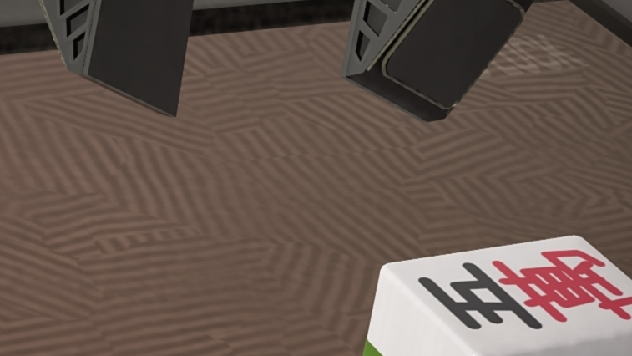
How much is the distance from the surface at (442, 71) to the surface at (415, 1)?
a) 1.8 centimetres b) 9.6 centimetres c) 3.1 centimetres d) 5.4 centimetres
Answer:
a)
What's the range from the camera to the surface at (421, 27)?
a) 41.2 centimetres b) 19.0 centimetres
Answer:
a)
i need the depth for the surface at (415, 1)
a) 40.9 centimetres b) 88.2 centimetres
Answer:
a)
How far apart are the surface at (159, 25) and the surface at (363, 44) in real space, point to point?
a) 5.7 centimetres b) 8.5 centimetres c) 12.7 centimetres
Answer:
a)
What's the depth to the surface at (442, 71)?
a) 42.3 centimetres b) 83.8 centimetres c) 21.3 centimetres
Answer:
a)
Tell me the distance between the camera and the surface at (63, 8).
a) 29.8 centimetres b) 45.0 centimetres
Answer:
b)
